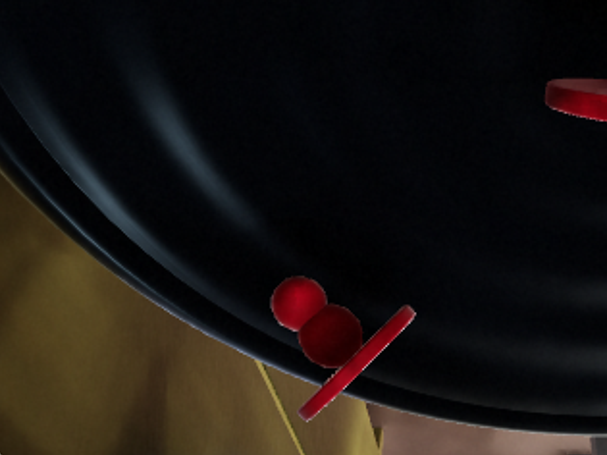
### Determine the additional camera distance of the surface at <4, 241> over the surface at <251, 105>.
68 millimetres

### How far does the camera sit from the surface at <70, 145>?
198 millimetres

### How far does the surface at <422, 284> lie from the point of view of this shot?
223 millimetres

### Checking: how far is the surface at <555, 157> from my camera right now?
189 millimetres

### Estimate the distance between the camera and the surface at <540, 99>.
180 millimetres

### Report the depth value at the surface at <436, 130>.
188 millimetres

